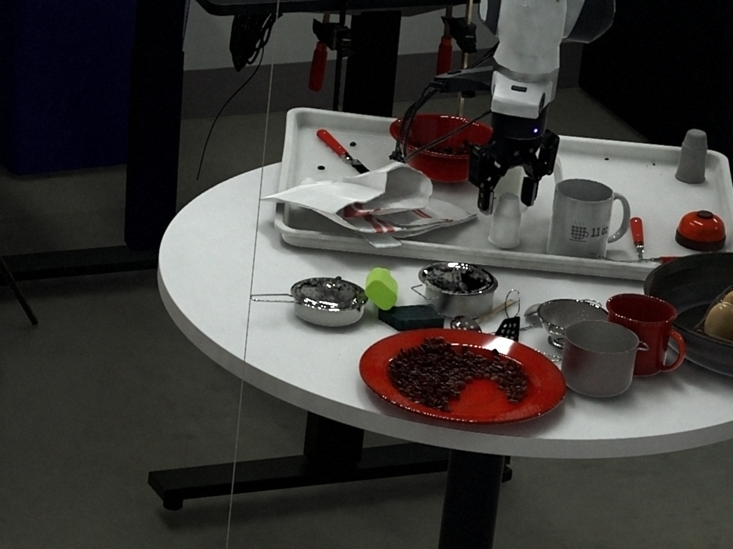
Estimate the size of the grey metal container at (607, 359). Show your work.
Actual span ≈ 10.1 cm
Edge pixels: (560, 338), (632, 375)
Span in pixels = √((632 − 560)² + (375 − 338)²) = 81 px
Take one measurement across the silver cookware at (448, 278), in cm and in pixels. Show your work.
Actual span ≈ 10.0 cm
Edge pixels: (419, 278), (493, 278)
Span in pixels = 493 − 419 = 74 px
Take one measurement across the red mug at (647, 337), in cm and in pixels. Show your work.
Actual span ≈ 11.0 cm
Edge pixels: (636, 294), (656, 373)
Span in pixels = √((656 − 636)² + (373 − 294)²) = 81 px
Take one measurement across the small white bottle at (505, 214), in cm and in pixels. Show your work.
Actual span ≈ 7.6 cm
Edge pixels: (503, 247), (507, 192)
Span in pixels = √((507 − 503)² + (247 − 192)²) = 55 px
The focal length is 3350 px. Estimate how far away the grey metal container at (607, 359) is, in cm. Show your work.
Depth = focal length × actual span / span in pixels = 3350 × 10.1 / 81 = 417.7 cm
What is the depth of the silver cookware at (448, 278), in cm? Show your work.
Depth = focal length × actual span / span in pixels = 3350 × 10.0 / 74 = 452.7 cm
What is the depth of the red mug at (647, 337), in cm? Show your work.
Depth = focal length × actual span / span in pixels = 3350 × 11.0 / 81 = 454.9 cm
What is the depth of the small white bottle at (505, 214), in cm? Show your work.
Depth = focal length × actual span / span in pixels = 3350 × 7.6 / 55 = 462.9 cm
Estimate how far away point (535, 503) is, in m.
5.481
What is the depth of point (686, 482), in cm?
560.8
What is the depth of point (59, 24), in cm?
629.3
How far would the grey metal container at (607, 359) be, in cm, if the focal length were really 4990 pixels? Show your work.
Depth = focal length × actual span / span in pixels = 4990 × 10.1 / 81 = 622.2 cm
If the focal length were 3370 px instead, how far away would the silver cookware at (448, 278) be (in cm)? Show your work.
Depth = focal length × actual span / span in pixels = 3370 × 10.0 / 74 = 455.4 cm
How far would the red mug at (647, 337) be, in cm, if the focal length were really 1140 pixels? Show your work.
Depth = focal length × actual span / span in pixels = 1140 × 11.0 / 81 = 154.8 cm
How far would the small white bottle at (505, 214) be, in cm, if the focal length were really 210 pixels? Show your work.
Depth = focal length × actual span / span in pixels = 210 × 7.6 / 55 = 29.0 cm
